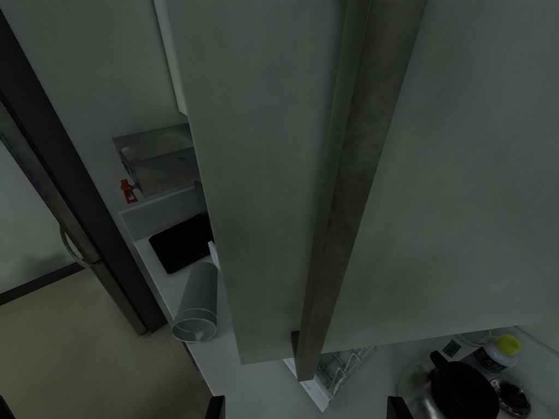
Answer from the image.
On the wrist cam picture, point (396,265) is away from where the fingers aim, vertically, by 0.053 meters up.
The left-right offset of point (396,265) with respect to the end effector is 0.064 meters right.
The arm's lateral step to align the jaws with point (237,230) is 0.034 meters left.
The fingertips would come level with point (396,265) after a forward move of 0.043 meters.
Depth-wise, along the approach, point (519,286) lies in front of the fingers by 0.083 meters.
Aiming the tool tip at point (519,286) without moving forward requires 0.190 meters right and 0.020 meters up.
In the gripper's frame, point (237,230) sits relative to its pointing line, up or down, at 0.083 meters up.
